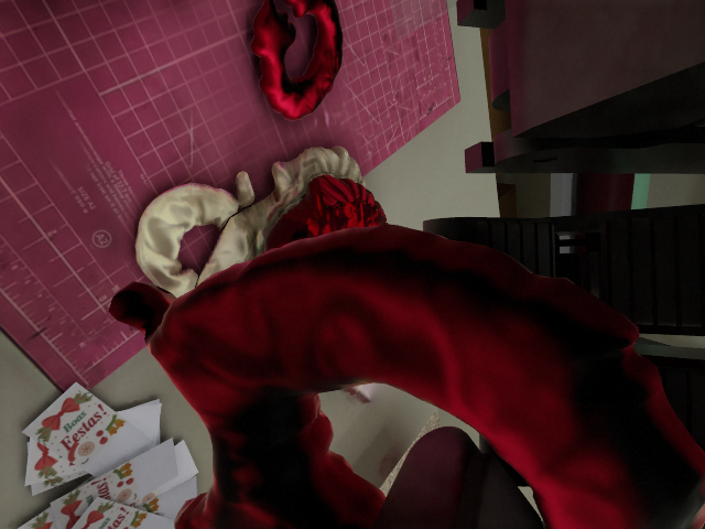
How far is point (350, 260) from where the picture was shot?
66mm

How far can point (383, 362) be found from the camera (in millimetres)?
70

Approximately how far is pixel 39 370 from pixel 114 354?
0.129 feet

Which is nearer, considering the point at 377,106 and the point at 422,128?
the point at 377,106

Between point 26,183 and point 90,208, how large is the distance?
3.2 centimetres

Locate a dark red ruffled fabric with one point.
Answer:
(307, 206)

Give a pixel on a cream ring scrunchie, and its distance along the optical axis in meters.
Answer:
[173, 211], 0.281 meters

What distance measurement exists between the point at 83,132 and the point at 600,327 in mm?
268

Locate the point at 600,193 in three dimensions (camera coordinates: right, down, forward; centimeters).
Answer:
(45.9, -13.1, 85.2)

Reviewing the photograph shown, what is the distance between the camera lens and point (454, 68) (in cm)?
48.2

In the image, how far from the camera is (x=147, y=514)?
31.8 cm

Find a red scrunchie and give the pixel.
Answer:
(289,97)

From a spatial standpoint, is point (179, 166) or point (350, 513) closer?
point (350, 513)

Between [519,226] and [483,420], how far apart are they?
39 millimetres

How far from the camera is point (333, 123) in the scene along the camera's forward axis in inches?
14.77

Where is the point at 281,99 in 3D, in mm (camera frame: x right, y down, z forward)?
(-48, -110, 309)

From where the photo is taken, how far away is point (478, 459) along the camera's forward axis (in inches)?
2.90

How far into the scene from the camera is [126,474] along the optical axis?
30.1 cm

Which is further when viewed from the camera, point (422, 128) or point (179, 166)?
point (422, 128)

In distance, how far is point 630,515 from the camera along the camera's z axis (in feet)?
0.214
